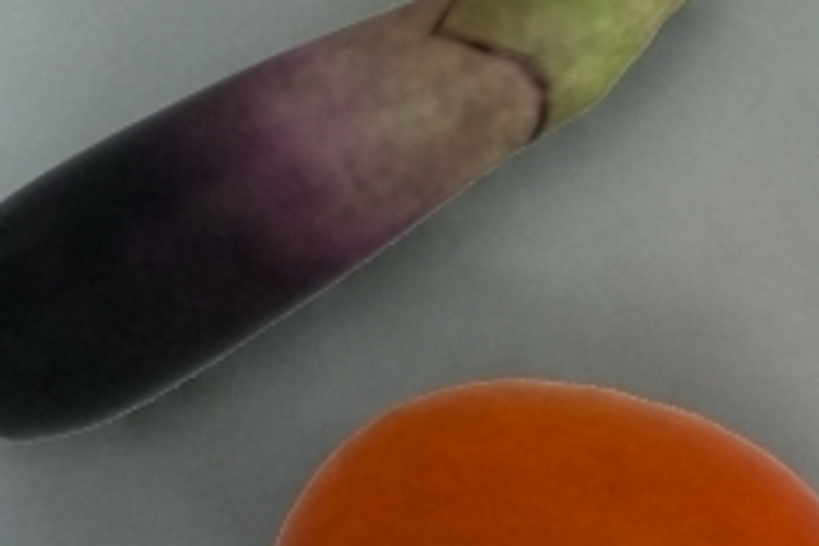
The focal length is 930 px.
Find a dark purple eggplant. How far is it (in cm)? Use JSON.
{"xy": [36, 292], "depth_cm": 13.6}
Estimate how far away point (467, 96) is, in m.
0.136
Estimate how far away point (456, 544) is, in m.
0.080
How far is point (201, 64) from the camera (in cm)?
18.5
